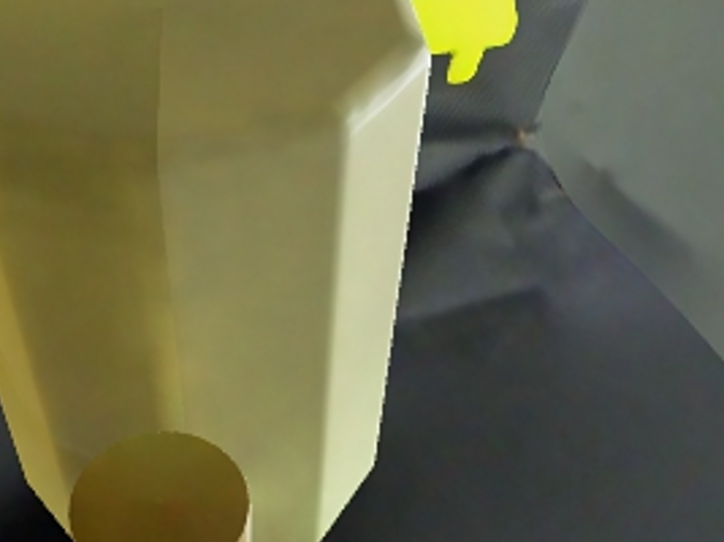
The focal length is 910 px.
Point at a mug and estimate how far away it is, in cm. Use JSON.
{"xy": [207, 375], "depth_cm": 14.4}
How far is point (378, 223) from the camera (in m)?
0.145
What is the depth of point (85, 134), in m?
0.117
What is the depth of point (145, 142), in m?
0.116
